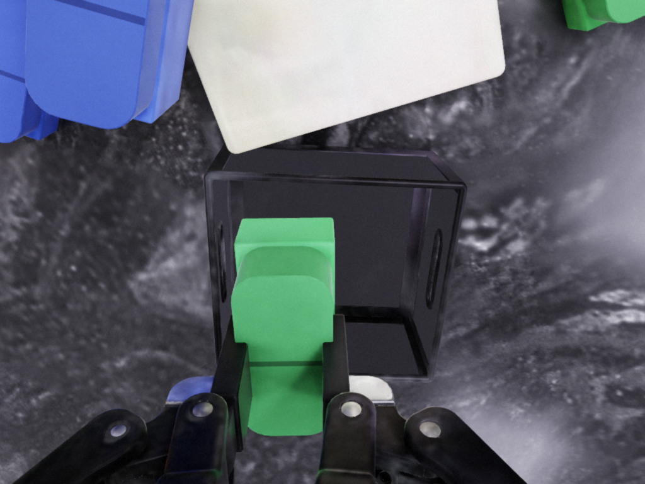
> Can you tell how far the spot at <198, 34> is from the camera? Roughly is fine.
Depth: 18 cm.
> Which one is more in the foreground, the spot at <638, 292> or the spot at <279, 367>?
The spot at <279, 367> is in front.
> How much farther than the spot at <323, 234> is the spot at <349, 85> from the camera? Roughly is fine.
Roughly 3 cm.
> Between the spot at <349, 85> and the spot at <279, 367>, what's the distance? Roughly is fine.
11 cm or so.
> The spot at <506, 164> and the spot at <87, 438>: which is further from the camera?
The spot at <506, 164> is farther.
